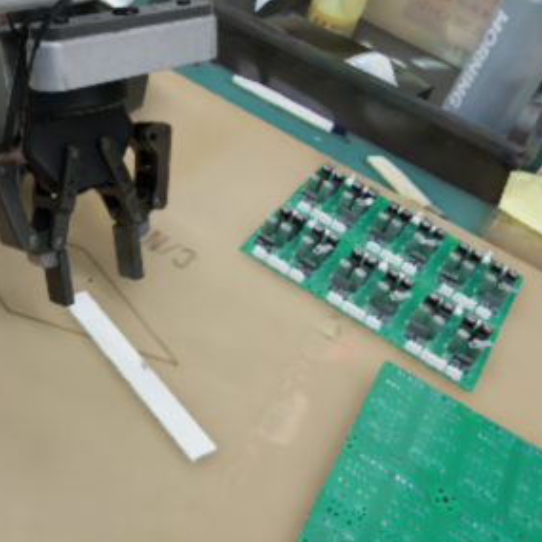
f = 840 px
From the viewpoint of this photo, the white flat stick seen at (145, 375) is 21.9 in away.
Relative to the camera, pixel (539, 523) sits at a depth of 22.0 in.
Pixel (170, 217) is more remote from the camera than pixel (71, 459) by 7.5 in.
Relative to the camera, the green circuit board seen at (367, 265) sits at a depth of 27.6 in.
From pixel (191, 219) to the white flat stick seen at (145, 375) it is 7.1 in.
